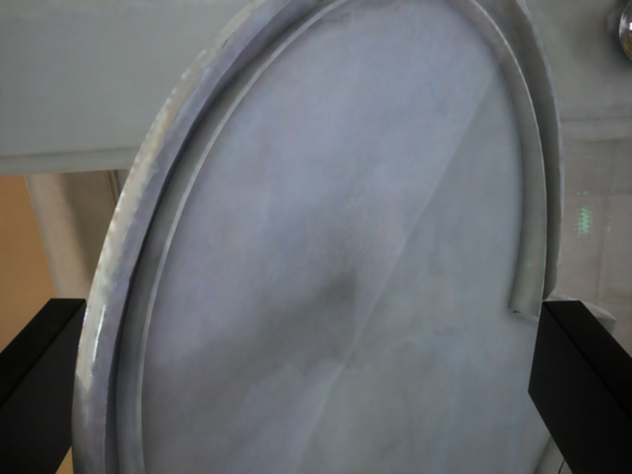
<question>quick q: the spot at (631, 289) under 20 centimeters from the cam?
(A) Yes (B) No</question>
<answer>B</answer>
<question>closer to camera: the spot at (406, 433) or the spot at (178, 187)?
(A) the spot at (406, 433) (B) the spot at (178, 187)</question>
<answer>B</answer>
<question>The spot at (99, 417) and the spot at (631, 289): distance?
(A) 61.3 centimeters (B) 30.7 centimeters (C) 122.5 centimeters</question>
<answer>A</answer>
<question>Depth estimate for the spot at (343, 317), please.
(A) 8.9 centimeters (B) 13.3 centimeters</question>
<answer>B</answer>
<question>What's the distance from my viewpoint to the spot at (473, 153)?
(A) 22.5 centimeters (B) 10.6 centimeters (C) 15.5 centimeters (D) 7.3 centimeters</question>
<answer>C</answer>
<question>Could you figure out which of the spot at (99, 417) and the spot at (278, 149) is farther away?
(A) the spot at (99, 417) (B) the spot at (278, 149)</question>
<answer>B</answer>
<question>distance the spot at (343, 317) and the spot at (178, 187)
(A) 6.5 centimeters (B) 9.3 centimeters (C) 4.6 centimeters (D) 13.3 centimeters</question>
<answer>A</answer>
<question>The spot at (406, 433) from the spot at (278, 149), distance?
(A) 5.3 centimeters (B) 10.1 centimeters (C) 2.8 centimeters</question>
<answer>B</answer>
